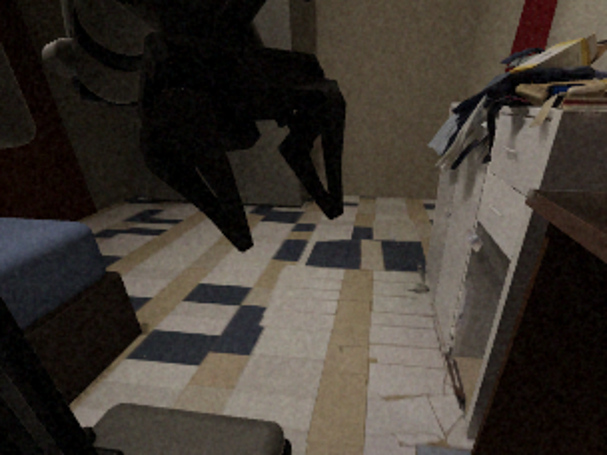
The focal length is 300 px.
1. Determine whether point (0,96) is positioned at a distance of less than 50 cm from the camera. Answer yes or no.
Yes
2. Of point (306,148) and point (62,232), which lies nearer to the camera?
That would be point (306,148).
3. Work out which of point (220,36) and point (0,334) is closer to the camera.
The closer one is point (220,36).
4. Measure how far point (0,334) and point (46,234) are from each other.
It comes to 73.2 cm.
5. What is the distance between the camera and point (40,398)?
It's 49.7 cm away.
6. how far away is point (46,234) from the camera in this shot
Around 105.9 cm.
